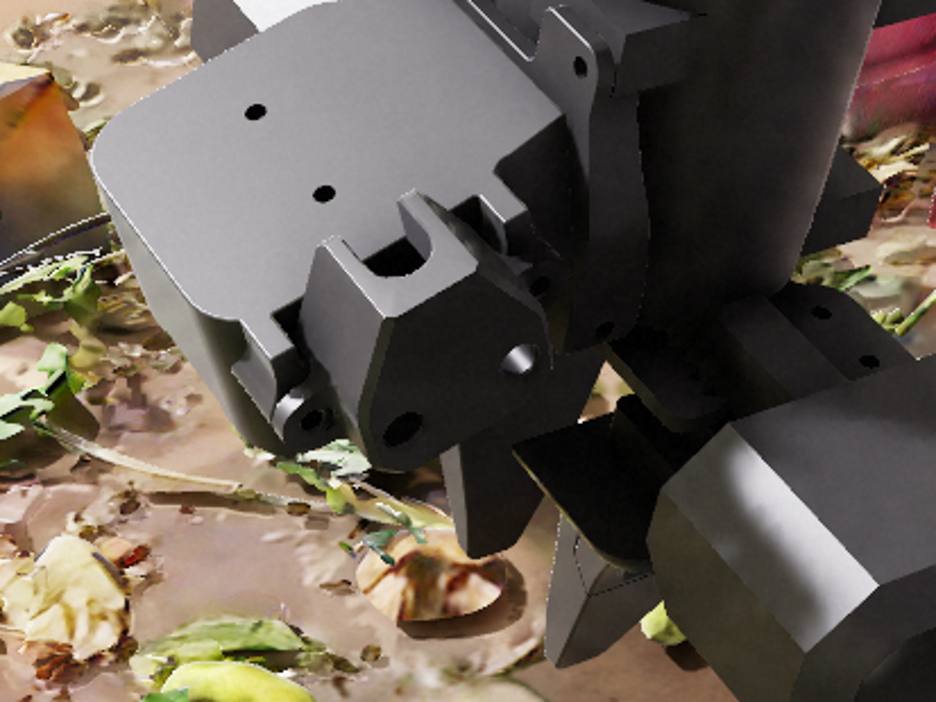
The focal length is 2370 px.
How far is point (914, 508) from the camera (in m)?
0.315
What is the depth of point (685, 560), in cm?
32.7
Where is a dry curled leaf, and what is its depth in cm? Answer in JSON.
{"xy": [94, 594], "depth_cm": 51.8}
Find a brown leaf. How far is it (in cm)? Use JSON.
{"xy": [422, 596], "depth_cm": 50.5}
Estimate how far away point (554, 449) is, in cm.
36.4
